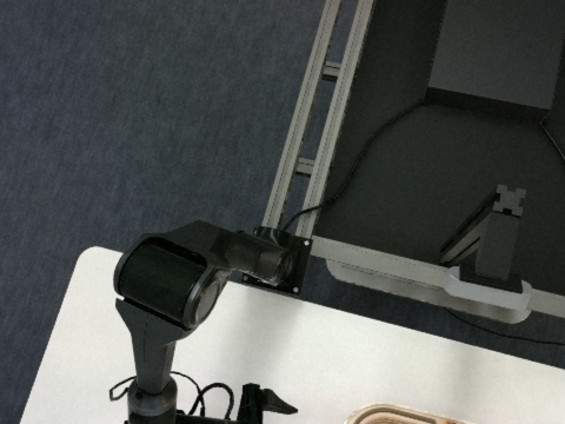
Input: how far away is the spot at <13, 310> from the camera in this shot
Report lengths in centimetres. Reply in plain English.
Output: Depth: 190.2 cm.
Input: Estimate how far the spot at <292, 259> lies from the spot at <13, 310> in the physical scene. Report lengths in centimetres. Reply in plain English.
Output: I'd say 142.2 cm.
Input: Tell me the distance from the viewpoint to the spot at <290, 101>. Report lengths in centimetres. Reply in plain English.
Output: I'd say 191.2 cm.
Input: From the camera's viewpoint, is the spot at <400, 298> closer in than the spot at <457, 28>?
Output: no
Input: From where this photo was taken, how far away is the spot at <486, 192> in centimetres? Reply in plain English.
Output: I'd estimate 94.7 cm.
Input: i need the depth for the spot at <100, 399>
Report lengths in centimetres. Reply in plain English.
Output: Around 101.5 cm.
Input: What's the depth of the spot at <292, 259> in this frame in centimetres? Reply in plain English.
Output: Around 92.0 cm.
